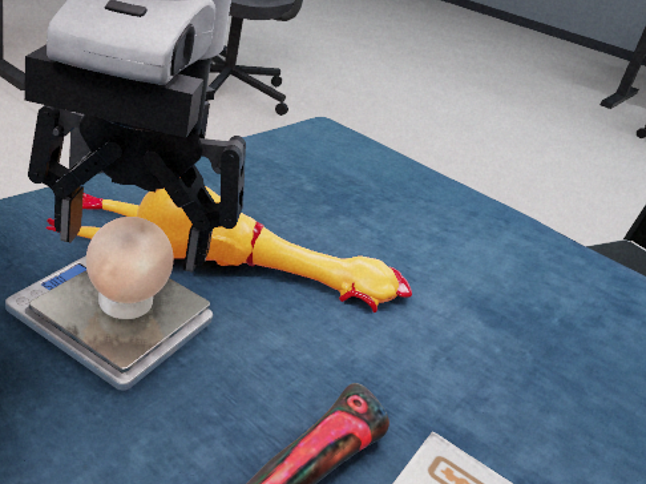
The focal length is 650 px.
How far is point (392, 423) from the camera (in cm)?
45.9
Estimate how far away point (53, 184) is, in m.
0.452
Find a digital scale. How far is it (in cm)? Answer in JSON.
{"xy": [60, 294], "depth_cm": 49.0}
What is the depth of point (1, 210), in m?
0.604
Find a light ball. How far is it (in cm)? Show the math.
Pixel: (138, 269)
Opposite edges: (86, 259), (172, 259)
Span in the image = 172 − 86 = 86 px
True span ≈ 6.0 cm
Distance = focal length × true span / span in the image = 650 × 6.0 / 86 = 45.3 cm
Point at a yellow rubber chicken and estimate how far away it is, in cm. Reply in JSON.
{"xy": [367, 282], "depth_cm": 57.5}
